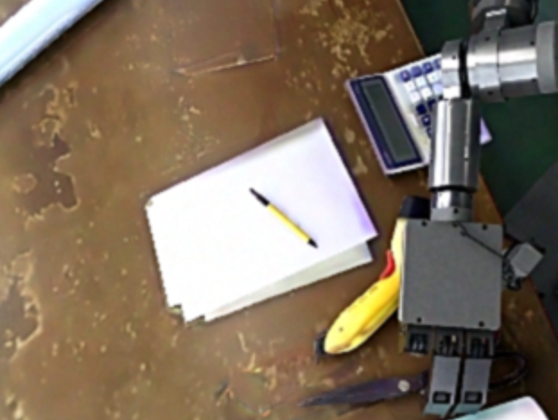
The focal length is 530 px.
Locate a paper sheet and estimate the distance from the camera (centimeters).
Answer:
(216, 221), 78.7 centimeters

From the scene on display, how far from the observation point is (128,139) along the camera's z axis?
0.89 meters

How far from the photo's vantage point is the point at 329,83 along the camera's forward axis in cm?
82.2

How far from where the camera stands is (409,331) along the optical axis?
49.3 centimetres

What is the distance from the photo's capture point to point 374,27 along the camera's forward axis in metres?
0.83

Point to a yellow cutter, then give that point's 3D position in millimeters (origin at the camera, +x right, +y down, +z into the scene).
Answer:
(370, 307), at (114, 121, 639)

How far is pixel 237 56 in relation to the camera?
0.89 meters

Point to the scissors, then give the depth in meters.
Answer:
(386, 390), 0.636 meters

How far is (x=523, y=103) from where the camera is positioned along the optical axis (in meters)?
1.62

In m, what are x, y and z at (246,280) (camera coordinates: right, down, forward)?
(-0.043, 0.099, 0.742)

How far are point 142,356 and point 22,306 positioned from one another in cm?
21.8

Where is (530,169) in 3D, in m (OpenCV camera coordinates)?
(0.767, -0.124, 1.544)

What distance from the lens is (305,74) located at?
0.84 meters

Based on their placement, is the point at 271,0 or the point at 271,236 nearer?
the point at 271,236

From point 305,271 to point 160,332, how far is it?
0.730 ft

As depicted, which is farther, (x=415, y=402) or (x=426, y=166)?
(x=426, y=166)

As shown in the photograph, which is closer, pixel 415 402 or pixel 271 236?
pixel 415 402

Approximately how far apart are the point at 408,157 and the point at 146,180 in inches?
16.02

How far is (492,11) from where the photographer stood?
529 millimetres

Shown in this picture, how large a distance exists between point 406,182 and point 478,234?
0.802ft
